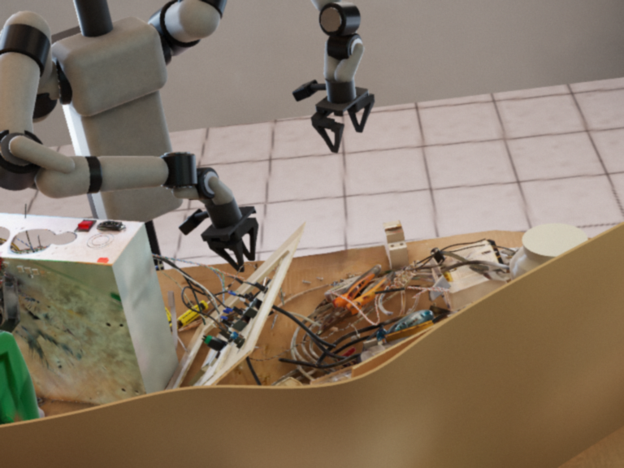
Q: Going by depth from the camera, is pixel (136, 243) the nearer one relative to pixel (162, 57)? Reply YES or NO.
A: YES
Q: How far is pixel (324, 132) from me, looking through this camera? In centimetres, please.
A: 229
Q: Could you estimate how far the cream framed panel at (243, 331) is from the camera? In centimetres, please.
A: 189
Q: Which would the camera see as farther away: pixel (42, 306) or pixel (122, 117)?
A: pixel (122, 117)
